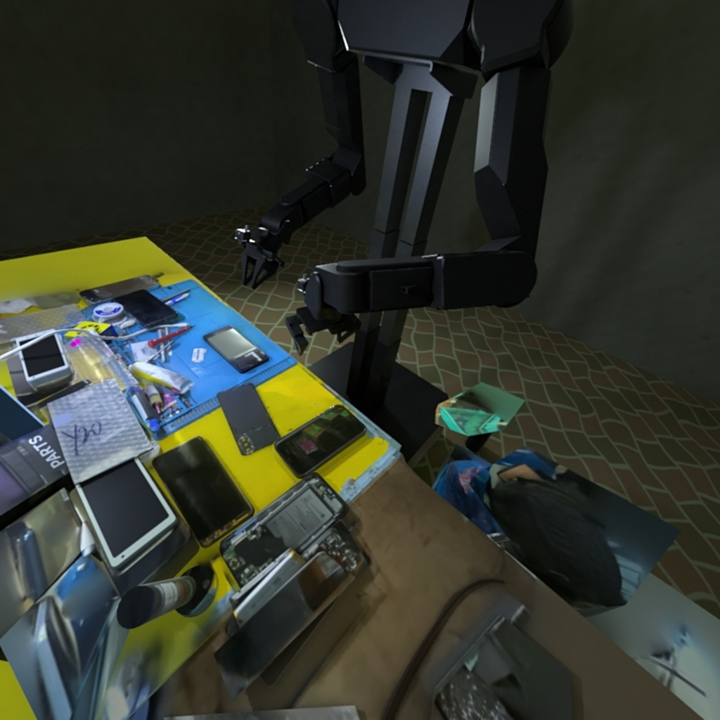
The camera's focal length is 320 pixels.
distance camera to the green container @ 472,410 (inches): 52.0
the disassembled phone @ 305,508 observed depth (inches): 18.9
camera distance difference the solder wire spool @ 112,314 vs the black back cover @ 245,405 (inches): 4.2
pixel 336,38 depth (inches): 24.2
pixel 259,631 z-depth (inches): 13.9
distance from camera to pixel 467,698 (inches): 14.1
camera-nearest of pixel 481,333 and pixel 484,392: pixel 484,392
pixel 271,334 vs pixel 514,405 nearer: pixel 514,405
